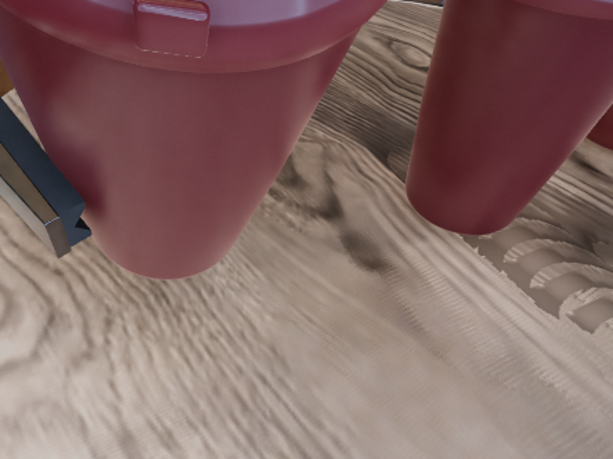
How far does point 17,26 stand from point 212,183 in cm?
4.8

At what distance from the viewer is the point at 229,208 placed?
126mm

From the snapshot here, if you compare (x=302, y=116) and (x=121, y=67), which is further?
(x=302, y=116)

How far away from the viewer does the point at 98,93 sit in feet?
0.261

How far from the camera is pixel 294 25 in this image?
7.3 cm

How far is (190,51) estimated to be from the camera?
0.220 ft

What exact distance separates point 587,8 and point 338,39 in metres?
0.124

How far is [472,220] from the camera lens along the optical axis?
24.7cm

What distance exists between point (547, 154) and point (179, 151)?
174mm

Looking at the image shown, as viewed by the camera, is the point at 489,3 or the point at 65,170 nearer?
the point at 65,170

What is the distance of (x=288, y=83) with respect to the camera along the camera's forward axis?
88mm

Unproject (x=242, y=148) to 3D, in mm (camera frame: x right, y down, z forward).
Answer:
(-15, -16, 100)

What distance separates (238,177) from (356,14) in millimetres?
45

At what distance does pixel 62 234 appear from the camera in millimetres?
118

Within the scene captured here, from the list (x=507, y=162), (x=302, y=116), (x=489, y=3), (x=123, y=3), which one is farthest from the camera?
(x=507, y=162)

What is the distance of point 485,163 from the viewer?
0.724 ft

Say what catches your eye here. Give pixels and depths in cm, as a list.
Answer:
- red cup (163,210): 11.6 cm

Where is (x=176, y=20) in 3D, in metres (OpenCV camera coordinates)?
(-0.018, -0.027, 0.063)
